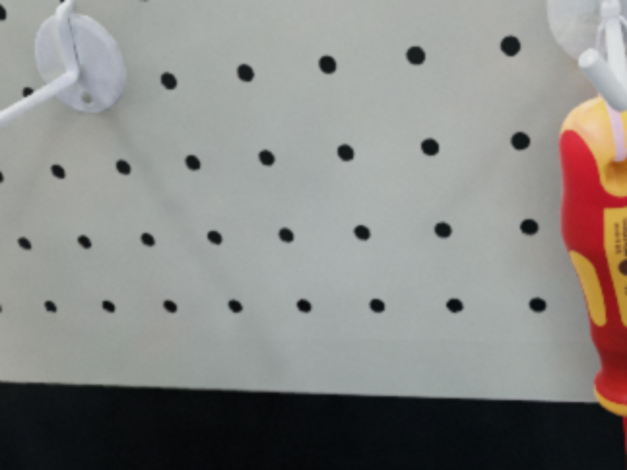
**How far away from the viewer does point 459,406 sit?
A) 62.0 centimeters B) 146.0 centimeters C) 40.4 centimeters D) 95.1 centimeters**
C

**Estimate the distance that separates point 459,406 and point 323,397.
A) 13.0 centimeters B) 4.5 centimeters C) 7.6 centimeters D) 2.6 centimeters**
C

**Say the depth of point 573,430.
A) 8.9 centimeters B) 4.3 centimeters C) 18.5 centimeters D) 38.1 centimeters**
D

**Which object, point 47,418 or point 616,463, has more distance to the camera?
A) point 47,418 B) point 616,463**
A

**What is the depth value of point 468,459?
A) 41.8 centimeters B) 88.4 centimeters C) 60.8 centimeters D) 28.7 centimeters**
A

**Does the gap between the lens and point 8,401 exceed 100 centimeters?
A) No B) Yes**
A

